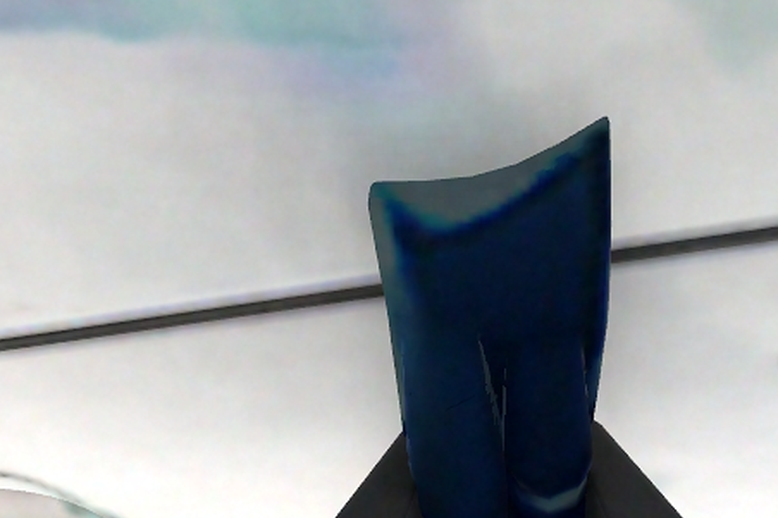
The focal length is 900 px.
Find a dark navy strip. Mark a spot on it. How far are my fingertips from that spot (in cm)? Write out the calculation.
Where the fingertips would meet: pixel (502, 458), depth ≈ 11.6 cm
Dark navy strip: pixel (505, 479), depth ≈ 9.6 cm
Forward = object depth − fingertip depth = 9.6 − 11.6 = -2.0 cm
Right of the fingertips ≈ 0.0 cm
Down from the fingertips ≈ -0.1 cm
Straight-line distance = √(forward² + right² + down²) = √((-2.0)² + 0.0² + (-0.1)²) = 2.0 cm
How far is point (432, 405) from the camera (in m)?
0.09
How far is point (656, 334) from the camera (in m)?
0.13
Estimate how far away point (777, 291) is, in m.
0.12
